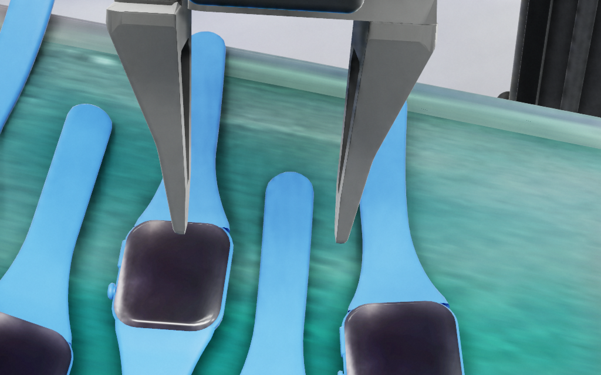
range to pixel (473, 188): 21.4 inches
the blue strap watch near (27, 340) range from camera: 18.7 inches
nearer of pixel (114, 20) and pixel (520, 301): pixel (114, 20)
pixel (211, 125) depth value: 21.9 inches
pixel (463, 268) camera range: 20.4 inches
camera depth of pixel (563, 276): 20.2 inches
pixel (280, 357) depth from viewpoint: 18.9 inches
